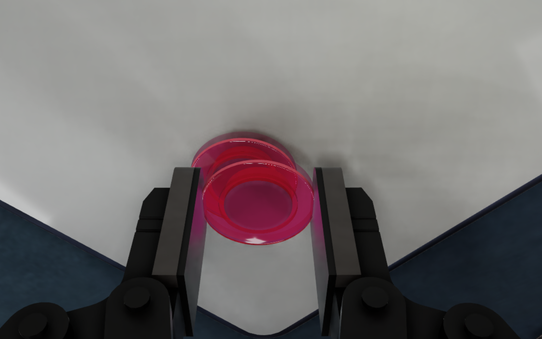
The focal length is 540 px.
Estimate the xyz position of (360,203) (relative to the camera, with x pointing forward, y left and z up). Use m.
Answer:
(0.133, -0.022, -0.008)

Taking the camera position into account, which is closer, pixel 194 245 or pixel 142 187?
pixel 194 245

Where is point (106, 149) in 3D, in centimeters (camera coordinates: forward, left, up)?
(15.3, 4.6, 0.5)

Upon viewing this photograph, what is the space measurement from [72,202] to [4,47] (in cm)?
5.2

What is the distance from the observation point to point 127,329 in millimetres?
99

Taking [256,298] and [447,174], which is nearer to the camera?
[447,174]

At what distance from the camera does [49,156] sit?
0.507 ft

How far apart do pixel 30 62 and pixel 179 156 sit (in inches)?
1.78

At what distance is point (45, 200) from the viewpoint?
0.165m

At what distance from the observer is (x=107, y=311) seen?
0.102 metres

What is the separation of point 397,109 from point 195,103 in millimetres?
53

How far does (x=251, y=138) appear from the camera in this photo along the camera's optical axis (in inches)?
5.63

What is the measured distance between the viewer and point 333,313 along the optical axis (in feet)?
0.379

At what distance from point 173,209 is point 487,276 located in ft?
0.419

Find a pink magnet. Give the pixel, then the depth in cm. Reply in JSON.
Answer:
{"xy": [259, 192], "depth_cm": 13.8}

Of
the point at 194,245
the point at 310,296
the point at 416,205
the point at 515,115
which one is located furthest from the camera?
the point at 310,296

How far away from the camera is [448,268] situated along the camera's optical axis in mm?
195

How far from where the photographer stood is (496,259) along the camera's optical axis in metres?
0.192
